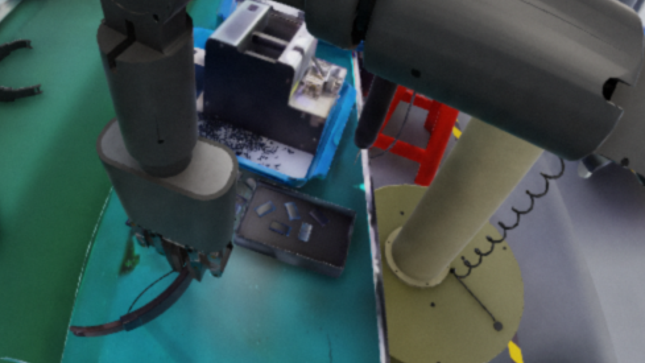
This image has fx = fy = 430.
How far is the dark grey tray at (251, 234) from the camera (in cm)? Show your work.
Real span ≈ 15.0 cm
Opposite edges: (244, 211), (349, 246)
Apparent span = √((349 − 244)² + (246 − 211)²) = 111 px
Depth = focal length × real span ÷ apparent span = 430 × 15.0 ÷ 111 = 58.1 cm
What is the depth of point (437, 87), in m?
0.147
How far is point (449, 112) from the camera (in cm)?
157.4
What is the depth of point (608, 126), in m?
0.122
